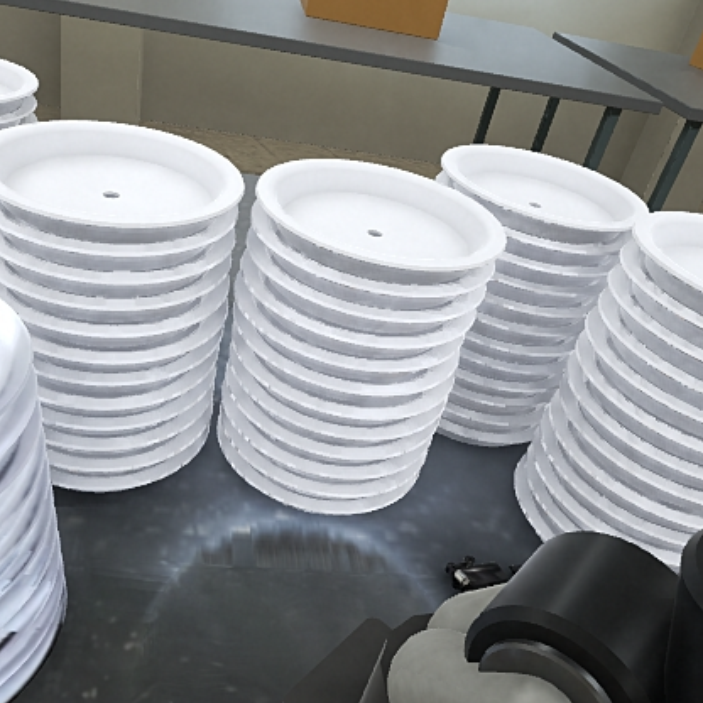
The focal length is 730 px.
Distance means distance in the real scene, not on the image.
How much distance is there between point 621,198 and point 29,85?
57.2cm

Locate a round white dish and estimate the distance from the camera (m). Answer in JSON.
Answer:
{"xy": [303, 196], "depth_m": 0.559}

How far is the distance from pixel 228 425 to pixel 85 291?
0.594ft

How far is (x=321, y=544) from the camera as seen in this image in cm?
56.3

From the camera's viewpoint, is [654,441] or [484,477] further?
[484,477]

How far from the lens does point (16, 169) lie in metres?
0.49

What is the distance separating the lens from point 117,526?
53.1 cm

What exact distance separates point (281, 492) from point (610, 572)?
370 mm

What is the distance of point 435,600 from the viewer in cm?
54.5

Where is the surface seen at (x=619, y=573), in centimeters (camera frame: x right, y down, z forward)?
(7.8, 6.5, 22.2)

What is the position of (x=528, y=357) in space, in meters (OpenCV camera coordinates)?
(0.154, 0.005, 0.656)

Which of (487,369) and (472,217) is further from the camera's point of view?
(487,369)

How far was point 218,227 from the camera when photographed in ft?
1.57

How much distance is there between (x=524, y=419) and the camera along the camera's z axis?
0.69m

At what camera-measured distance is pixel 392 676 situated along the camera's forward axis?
255 mm

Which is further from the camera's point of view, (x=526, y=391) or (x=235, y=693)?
(x=526, y=391)

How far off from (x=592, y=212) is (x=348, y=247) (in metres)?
0.32

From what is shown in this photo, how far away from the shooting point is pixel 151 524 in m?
0.54
